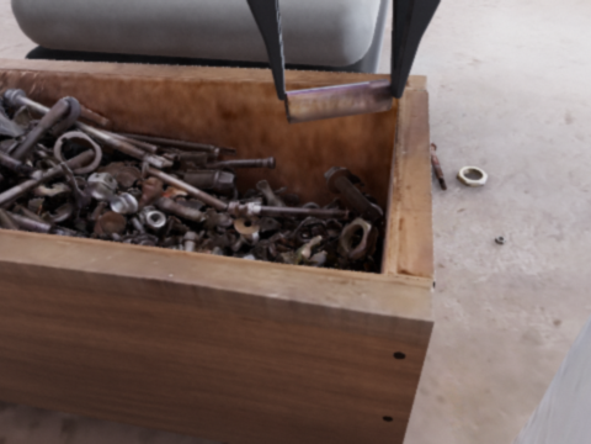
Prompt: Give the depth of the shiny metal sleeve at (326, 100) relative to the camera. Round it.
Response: Maybe 10 inches.

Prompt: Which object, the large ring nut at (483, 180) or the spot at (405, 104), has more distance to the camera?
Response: The large ring nut at (483, 180).

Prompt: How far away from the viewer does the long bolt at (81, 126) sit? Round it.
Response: Roughly 16 inches from the viewpoint.

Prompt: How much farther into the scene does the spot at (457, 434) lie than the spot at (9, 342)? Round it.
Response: The spot at (457, 434) sits 2 inches further back.

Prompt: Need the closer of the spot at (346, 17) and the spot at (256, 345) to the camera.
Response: The closer one is the spot at (256, 345).

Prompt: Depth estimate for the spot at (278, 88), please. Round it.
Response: The depth is 10 inches.

